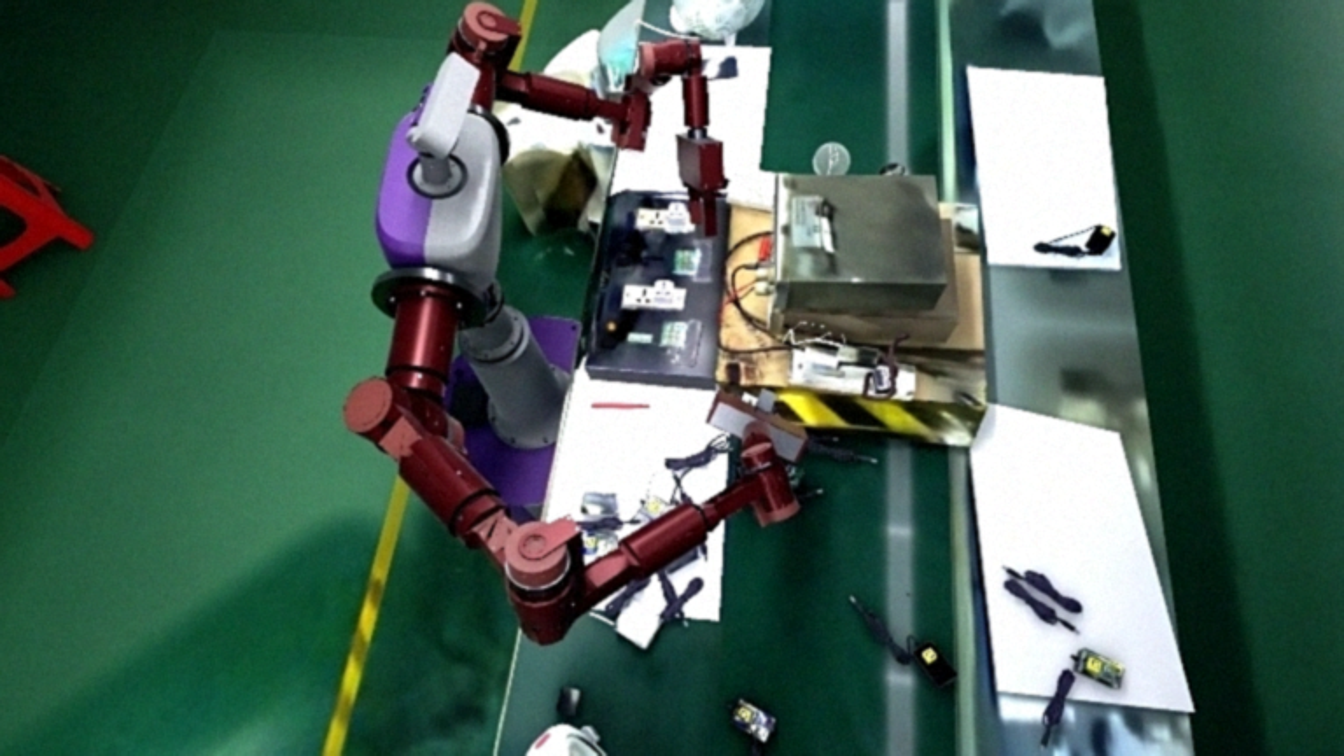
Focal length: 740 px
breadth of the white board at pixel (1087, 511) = 0.3 meters.
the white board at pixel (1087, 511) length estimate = 0.5 meters.
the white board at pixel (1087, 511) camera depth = 1.3 meters.
